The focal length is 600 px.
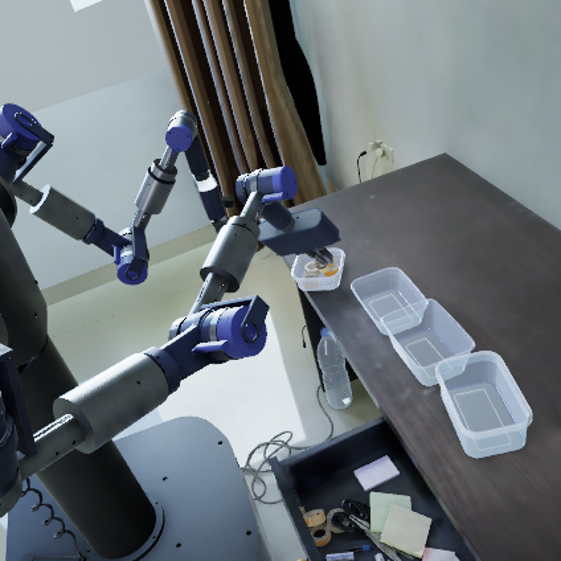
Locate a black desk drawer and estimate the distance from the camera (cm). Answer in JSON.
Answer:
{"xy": [331, 469], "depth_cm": 118.0}

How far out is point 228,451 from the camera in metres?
1.512

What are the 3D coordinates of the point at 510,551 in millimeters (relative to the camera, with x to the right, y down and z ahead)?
(334, 393, 851)

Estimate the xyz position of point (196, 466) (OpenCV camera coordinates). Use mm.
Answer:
(-211, 468, 1496)

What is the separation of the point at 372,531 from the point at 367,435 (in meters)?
0.178

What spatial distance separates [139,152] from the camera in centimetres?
278.7

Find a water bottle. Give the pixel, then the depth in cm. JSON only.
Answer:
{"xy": [342, 398], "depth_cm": 202.6}

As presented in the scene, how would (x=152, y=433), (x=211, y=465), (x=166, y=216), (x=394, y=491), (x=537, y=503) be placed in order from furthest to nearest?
(x=166, y=216)
(x=152, y=433)
(x=211, y=465)
(x=394, y=491)
(x=537, y=503)

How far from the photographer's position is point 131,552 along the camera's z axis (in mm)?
1321

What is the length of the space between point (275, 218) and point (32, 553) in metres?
0.973

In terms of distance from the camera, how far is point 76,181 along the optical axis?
108.13 inches

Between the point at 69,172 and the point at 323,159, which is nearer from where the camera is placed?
the point at 69,172

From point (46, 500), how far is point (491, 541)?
3.679 ft

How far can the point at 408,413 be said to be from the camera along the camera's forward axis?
1.088 metres

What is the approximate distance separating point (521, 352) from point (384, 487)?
0.374 meters

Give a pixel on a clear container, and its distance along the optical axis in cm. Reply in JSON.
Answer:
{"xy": [445, 340], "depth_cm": 120.1}

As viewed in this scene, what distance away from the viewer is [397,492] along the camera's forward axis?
3.753 feet

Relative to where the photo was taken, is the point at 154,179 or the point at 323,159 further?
the point at 323,159

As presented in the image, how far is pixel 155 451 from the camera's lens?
1562 mm

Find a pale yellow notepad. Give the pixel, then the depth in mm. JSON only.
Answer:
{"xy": [406, 533], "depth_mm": 1050}

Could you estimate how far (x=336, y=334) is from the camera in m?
1.300
